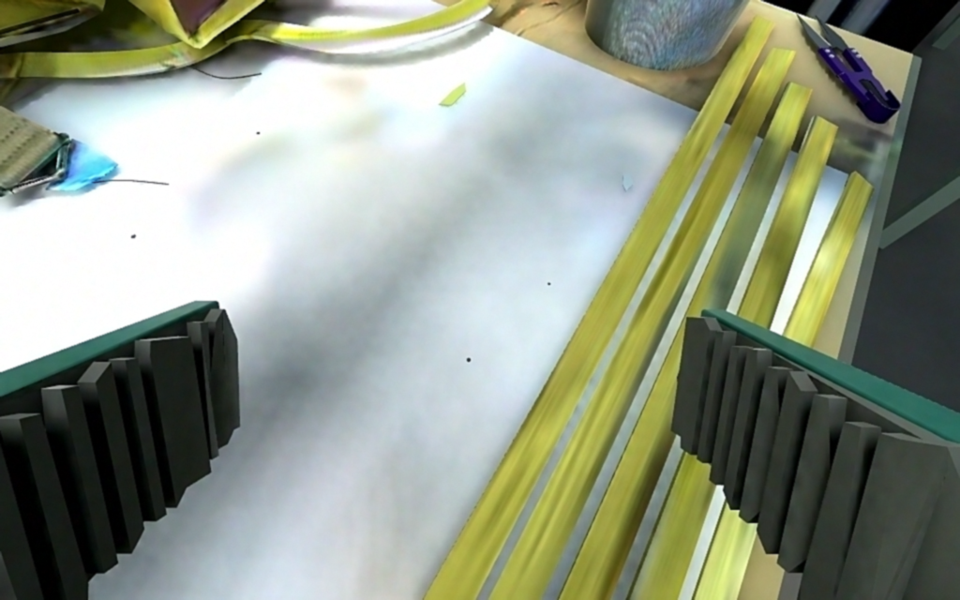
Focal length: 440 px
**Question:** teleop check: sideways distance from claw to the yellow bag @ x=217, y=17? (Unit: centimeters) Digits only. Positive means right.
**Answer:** -13

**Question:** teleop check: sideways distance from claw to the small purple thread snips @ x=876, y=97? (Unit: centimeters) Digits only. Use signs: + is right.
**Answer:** +24

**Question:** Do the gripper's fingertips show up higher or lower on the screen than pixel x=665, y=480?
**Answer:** higher

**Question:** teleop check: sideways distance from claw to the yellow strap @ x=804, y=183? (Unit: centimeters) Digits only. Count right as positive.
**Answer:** +18

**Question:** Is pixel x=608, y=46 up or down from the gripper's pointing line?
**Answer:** up

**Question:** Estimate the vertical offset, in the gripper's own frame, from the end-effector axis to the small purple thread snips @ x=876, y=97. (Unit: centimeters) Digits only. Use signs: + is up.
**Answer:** +8

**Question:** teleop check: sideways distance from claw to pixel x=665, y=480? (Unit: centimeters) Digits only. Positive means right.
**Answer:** +7

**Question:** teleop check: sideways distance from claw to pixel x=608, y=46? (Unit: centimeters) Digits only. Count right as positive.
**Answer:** +9

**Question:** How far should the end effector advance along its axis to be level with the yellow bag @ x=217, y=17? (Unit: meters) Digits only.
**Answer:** 0.18

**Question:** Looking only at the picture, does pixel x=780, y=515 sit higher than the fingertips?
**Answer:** no

